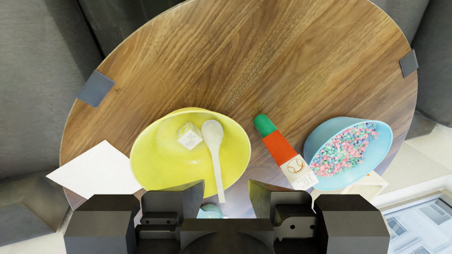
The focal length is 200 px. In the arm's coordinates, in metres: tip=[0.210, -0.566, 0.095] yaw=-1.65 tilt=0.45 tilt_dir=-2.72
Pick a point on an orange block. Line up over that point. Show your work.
Orange block: at (276, 147)
Spot straight below the gripper: (207, 115)
Offset right in the image ≈ 0.084 m
Offset up in the image ≈ -0.012 m
Image right, in the arm's axes = (cos(yaw), sin(yaw)) = (cos(-1.65), sin(-1.65)) = (-0.079, -0.997)
Image up, in the arm's axes = (-sin(yaw), cos(yaw)) = (0.997, -0.079)
Move = offset right × image right + offset up × image up = 0.084 × (-0.079, -0.997) + (-0.012) × (0.997, -0.079) = (-0.019, -0.083) m
Target = tip + move = (0.210, -0.566) + (-0.019, -0.083) = (0.191, -0.649) m
Distance to move = √((-0.019)² + (-0.083)²) = 0.085 m
Lined up to begin with (within 0.02 m)? 0.085 ≥ 0.02, so no
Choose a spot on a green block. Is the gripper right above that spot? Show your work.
Green block: at (260, 124)
Spot straight below the gripper: (207, 115)
Offset right in the image ≈ 0.086 m
Offset up in the image ≈ -0.015 m
Image right, in the arm's axes = (cos(yaw), sin(yaw)) = (cos(-1.65), sin(-1.65)) = (-0.079, -0.997)
Image up, in the arm's axes = (-sin(yaw), cos(yaw)) = (0.997, -0.079)
Move = offset right × image right + offset up × image up = 0.086 × (-0.079, -0.997) + (-0.015) × (0.997, -0.079) = (-0.022, -0.085) m
Target = tip + move = (0.210, -0.566) + (-0.022, -0.085) = (0.188, -0.651) m
Distance to move = √((-0.022)² + (-0.085)²) = 0.088 m
Lined up (within 0.02 m)? 0.088 ≥ 0.02, so no
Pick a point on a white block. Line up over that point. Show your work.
White block: at (186, 136)
Spot straight below the gripper: (207, 115)
Offset right in the image ≈ -0.037 m
Offset up in the image ≈ -0.015 m
Image right, in the arm's axes = (cos(yaw), sin(yaw)) = (cos(-1.65), sin(-1.65)) = (-0.079, -0.997)
Image up, in the arm's axes = (-sin(yaw), cos(yaw)) = (0.997, -0.079)
Move = offset right × image right + offset up × image up = -0.037 × (-0.079, -0.997) + (-0.015) × (0.997, -0.079) = (-0.012, 0.038) m
Target = tip + move = (0.210, -0.566) + (-0.012, 0.038) = (0.198, -0.528) m
Distance to move = √((-0.012)² + 0.038²) = 0.040 m
Lined up to begin with (within 0.02 m)? 0.040 ≥ 0.02, so no
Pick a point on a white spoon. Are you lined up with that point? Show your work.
White spoon: at (209, 129)
Spot straight below the gripper: (207, 115)
Offset right in the image ≈ 0.003 m
Offset up in the image ≈ -0.025 m
Image right, in the arm's axes = (cos(yaw), sin(yaw)) = (cos(-1.65), sin(-1.65)) = (-0.079, -0.997)
Image up, in the arm's axes = (-sin(yaw), cos(yaw)) = (0.997, -0.079)
Move = offset right × image right + offset up × image up = 0.003 × (-0.079, -0.997) + (-0.025) × (0.997, -0.079) = (-0.025, -0.001) m
Target = tip + move = (0.210, -0.566) + (-0.025, -0.001) = (0.185, -0.567) m
Distance to move = √((-0.025)² + (-0.001)²) = 0.025 m
Lined up (within 0.02 m)? 0.025 ≥ 0.02, so no
